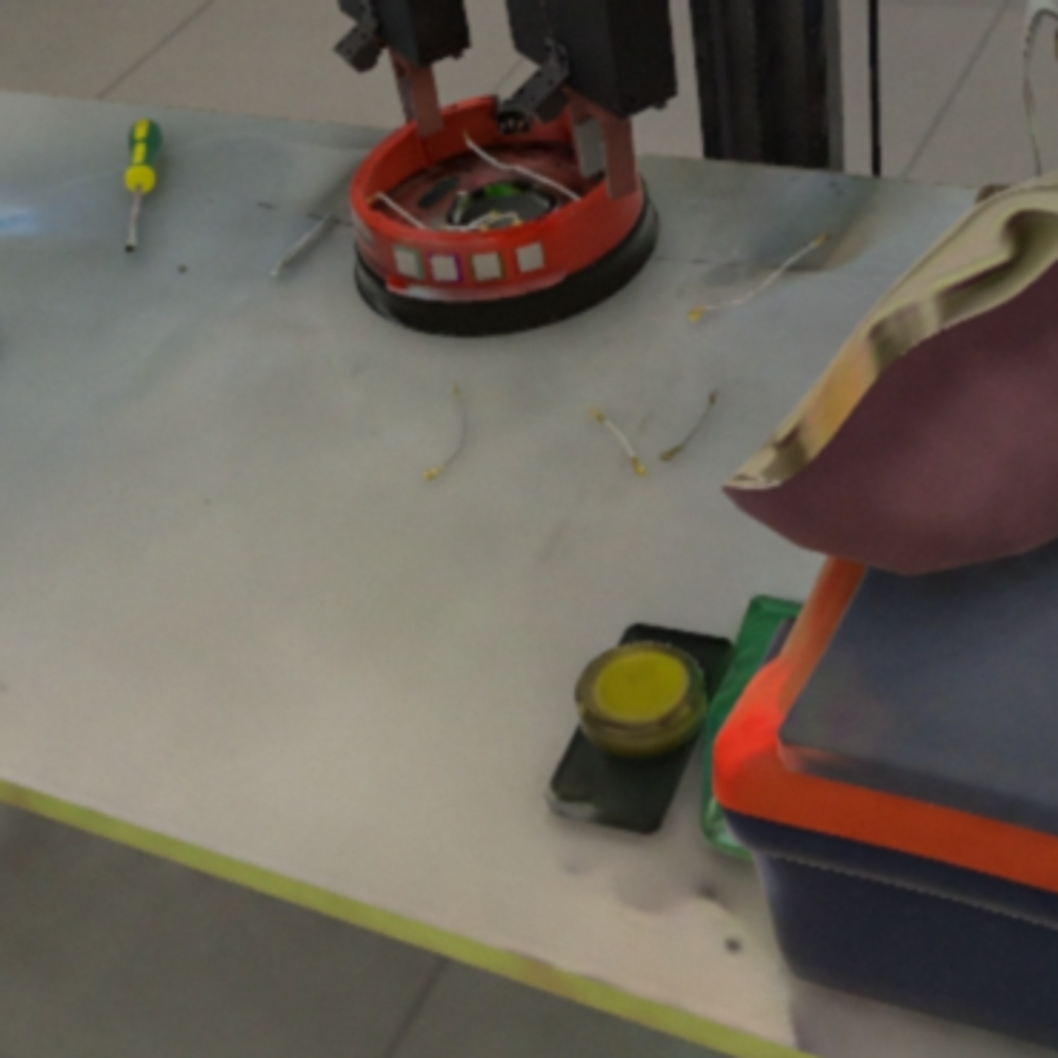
1. How wide do my fingers need to spread to hold the yellow tape roll? Reply in plain English.
Around 70 mm across.
2. Tell me the distance from the viewpoint to the yellow tape roll. Reply in plain English.
Around 951 mm.
